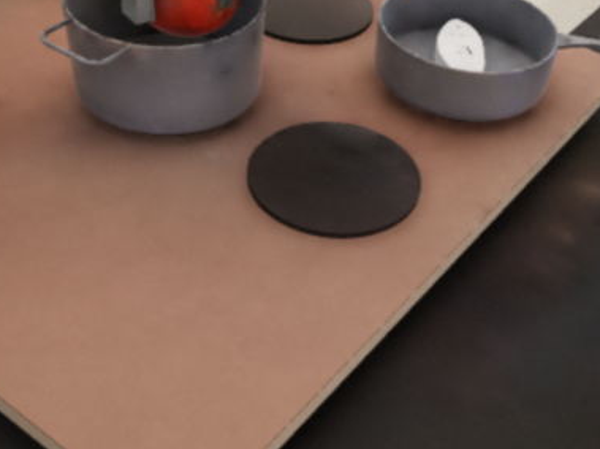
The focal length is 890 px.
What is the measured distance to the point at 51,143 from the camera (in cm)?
51.5

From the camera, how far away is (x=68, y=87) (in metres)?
0.556

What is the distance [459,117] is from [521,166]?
0.050 meters

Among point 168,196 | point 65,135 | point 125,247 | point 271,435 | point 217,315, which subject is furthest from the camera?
point 65,135

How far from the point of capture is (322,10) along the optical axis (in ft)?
2.102

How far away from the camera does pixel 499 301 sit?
1.645ft

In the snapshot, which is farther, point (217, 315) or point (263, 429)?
point (217, 315)

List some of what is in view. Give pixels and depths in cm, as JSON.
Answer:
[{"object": "red tomato", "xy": [200, 8], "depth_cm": 48.9}, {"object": "gray pan", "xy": [421, 79], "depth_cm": 53.8}]

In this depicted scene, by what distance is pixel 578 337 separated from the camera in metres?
0.484

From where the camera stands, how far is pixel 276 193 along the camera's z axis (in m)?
0.489

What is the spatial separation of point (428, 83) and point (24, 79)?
249 mm

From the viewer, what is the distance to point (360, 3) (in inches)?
25.66

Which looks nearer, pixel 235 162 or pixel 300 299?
pixel 300 299

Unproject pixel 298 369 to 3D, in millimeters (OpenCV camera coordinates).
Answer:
(-1, 66, 406)

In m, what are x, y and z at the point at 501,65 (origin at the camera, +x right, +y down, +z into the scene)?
(0.137, -0.109, 0.597)

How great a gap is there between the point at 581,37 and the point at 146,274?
1.033 feet

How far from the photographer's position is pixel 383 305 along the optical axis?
0.437 m

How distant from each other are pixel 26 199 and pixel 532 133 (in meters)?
0.304
